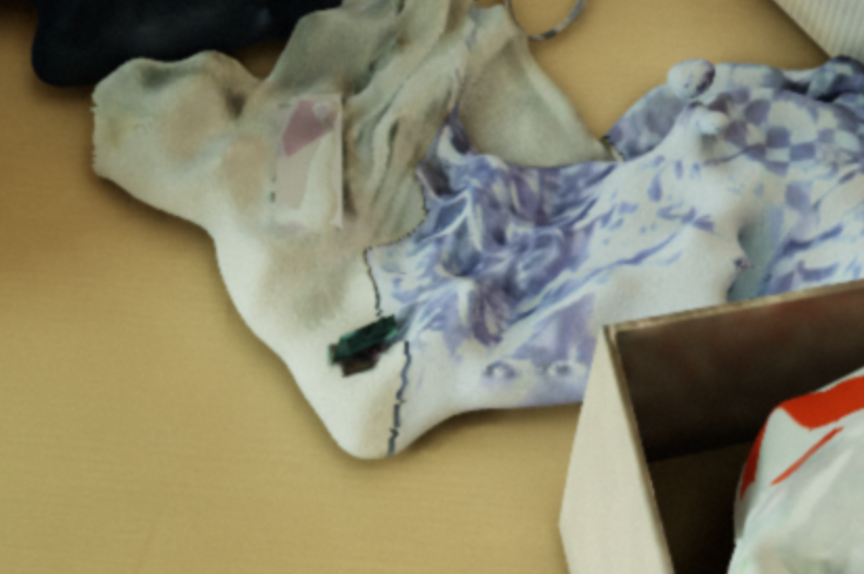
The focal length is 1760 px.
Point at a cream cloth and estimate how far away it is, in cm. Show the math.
Position in the image: (380, 65)
Endpoints: (224, 284), (517, 22)
Size in pixels = sqrt((517 - 224)^2 + (284 - 22)^2) = 393 px
True size: about 24.7 cm
Distance = focal length * true size / size in pixels = 1760 * 24.7 / 393 = 110.6 cm
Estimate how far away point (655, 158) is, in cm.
102.1
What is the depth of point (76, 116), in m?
1.073
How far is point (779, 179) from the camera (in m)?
1.017
